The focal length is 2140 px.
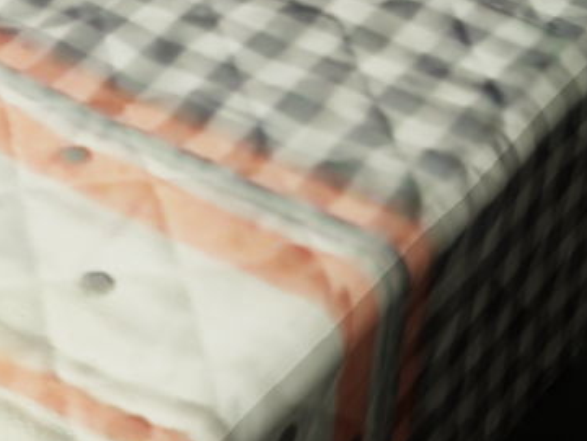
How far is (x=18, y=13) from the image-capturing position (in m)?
0.58

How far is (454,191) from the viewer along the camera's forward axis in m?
0.54

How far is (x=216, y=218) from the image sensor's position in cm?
52.2

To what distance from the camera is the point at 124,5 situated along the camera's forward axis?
0.59m

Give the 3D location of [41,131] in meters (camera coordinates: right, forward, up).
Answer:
(-0.064, 0.542, 0.023)

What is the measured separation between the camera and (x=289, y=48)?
0.58 m

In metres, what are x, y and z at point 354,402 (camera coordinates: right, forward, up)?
(0.015, 0.522, -0.044)

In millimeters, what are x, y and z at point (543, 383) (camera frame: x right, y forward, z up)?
(76, 656, -49)

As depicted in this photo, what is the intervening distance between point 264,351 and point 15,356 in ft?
0.18

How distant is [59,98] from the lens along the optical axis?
0.55 metres

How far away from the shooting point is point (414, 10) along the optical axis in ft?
1.96

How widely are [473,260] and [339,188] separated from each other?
4.6 cm

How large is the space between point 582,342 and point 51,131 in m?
0.21

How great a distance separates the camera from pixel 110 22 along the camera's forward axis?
1.907ft

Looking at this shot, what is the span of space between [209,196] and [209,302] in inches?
1.53

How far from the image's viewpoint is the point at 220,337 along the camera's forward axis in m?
0.49
